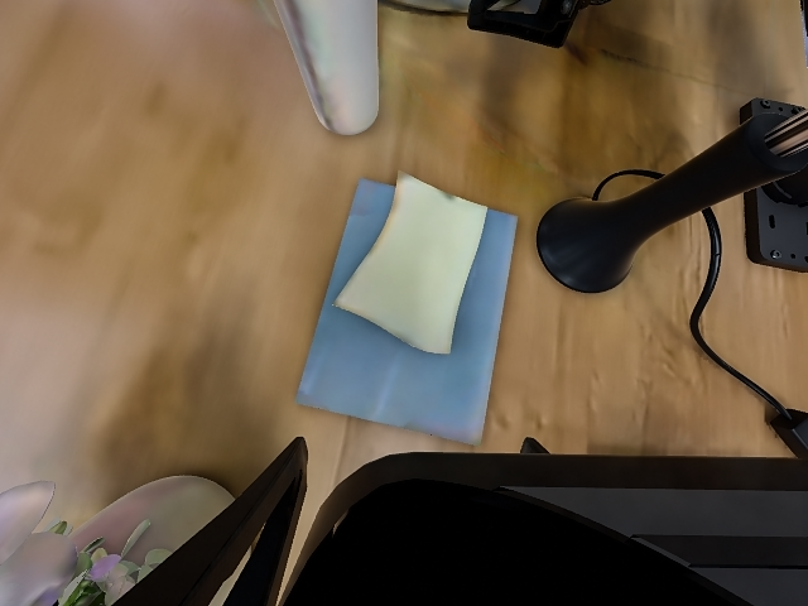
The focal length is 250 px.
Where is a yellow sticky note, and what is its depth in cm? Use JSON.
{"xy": [448, 226], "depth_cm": 23.6}
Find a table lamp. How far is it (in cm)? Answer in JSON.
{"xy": [570, 243], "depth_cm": 23.3}
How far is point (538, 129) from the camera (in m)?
0.28
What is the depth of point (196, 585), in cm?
5.7
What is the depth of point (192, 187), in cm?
25.2
